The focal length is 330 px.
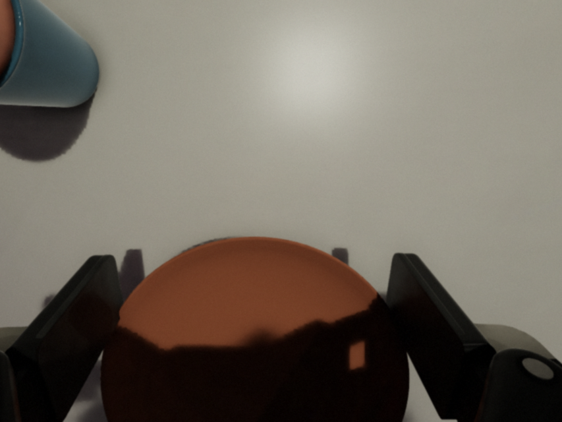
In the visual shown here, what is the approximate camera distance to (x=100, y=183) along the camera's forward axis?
0.14m

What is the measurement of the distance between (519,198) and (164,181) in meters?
0.15

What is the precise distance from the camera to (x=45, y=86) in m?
0.10

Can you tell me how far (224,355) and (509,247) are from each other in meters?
0.13

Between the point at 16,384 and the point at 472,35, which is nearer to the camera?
the point at 16,384

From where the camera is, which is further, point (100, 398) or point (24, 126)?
point (100, 398)

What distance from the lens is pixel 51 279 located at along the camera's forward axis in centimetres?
14.4

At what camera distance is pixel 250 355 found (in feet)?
0.37

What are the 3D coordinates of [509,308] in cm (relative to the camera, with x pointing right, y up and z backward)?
(10.5, -4.5, -16.1)

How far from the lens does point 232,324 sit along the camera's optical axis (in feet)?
0.36

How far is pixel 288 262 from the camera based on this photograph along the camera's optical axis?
0.10 meters

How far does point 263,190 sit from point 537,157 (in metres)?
0.12

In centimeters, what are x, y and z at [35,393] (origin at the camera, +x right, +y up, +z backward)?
(-4.9, -3.7, -6.4)

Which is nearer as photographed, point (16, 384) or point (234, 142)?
point (16, 384)

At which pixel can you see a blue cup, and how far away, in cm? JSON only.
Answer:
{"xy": [66, 65], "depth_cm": 10.4}

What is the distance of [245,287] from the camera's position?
0.11 m

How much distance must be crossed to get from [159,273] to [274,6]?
0.11 metres

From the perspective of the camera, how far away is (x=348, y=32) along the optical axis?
0.13 metres
